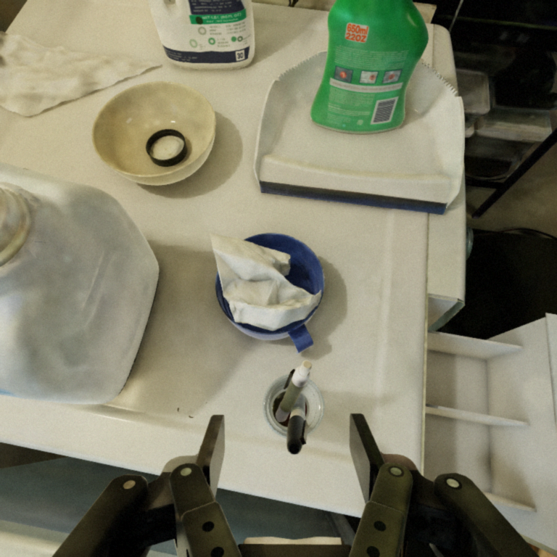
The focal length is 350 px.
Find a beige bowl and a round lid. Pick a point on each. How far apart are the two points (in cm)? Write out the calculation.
Beige bowl: at (145, 104), depth ≈ 45.5 cm
Round lid: at (171, 154), depth ≈ 45.1 cm
Offset in the image plane ≈ 7.3 cm
Depth offset = 45.5 − 45.1 = 0.4 cm
Distance = √(offset in the image plane² + depth offset²) = √(7.3² + 0.4²) = 7.3 cm
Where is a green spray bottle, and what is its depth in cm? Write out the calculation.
Location: (368, 88)
Edge pixels: (326, 57), (412, 73)
Apparent size = √((412 − 326)² + (73 − 57)²) = 87 px
True size ≈ 9.9 cm
Distance from the camera = focal length × true size / apparent size = 350 × 9.9 / 87 = 39.8 cm
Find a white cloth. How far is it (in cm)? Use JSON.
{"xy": [69, 75], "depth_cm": 50.5}
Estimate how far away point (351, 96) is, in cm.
42.2
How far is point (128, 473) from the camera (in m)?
0.76
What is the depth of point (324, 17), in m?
0.56
